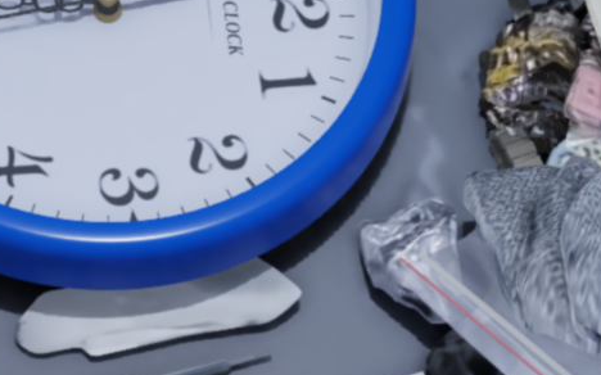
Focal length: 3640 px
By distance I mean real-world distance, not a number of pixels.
- straight-line distance the point at column 412, row 334 to the point at column 466, row 109: 0.1 meters.
- the point at column 438, row 333 distance from lens: 1.4 meters.
- distance camera to the point at column 452, row 16: 1.5 meters.
- distance from camera to the point at column 362, row 348: 1.4 meters.
- the point at column 491, row 138 distance to camera: 1.4 meters.
- est. distance the point at column 438, row 333 to the point at column 211, row 269: 0.1 meters.
- the point at column 466, row 109 range from camera: 1.5 meters.
- measured depth of the point at column 211, row 269: 1.4 meters.
